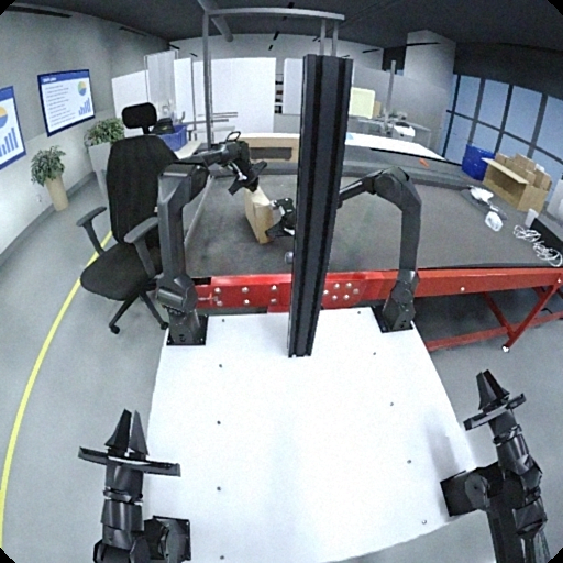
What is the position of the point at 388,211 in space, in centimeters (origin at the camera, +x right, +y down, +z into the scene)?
(52.4, -34.1, 120.4)

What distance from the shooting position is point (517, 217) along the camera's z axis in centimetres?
142.3

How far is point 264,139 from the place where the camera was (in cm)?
136.1

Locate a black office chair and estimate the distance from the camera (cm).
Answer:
[122, 280], 133.0 cm

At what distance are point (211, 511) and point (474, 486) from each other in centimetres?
49.2

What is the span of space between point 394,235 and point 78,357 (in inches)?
78.04

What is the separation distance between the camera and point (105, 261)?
1.45 m

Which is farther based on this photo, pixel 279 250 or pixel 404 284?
pixel 279 250

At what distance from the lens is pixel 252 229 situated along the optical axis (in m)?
1.02

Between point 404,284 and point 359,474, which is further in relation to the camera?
point 404,284

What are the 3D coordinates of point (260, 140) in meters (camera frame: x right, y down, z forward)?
(-0.121, -0.799, 1.363)

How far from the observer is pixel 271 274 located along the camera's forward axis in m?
0.83

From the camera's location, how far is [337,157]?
34.2 centimetres

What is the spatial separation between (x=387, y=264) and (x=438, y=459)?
64.5 cm

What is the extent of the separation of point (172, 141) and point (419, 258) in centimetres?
229.6

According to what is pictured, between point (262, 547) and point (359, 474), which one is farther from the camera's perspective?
point (359, 474)

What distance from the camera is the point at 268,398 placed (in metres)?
0.57

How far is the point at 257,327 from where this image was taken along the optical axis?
73.0 cm
